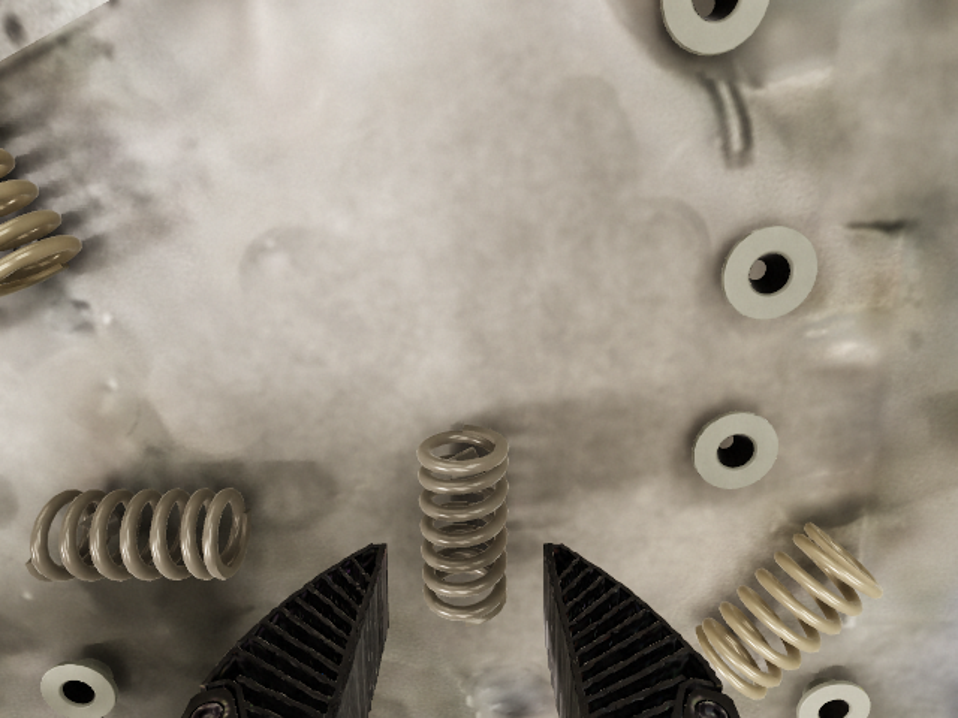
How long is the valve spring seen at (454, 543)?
Roughly 5.4 cm.
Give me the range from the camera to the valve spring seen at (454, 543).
Roughly 15.0 cm.
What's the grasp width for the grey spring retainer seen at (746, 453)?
Roughly 2.6 cm.
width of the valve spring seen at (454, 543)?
Roughly 2.5 cm.
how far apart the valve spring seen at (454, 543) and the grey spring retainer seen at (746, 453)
Roughly 9.2 cm.
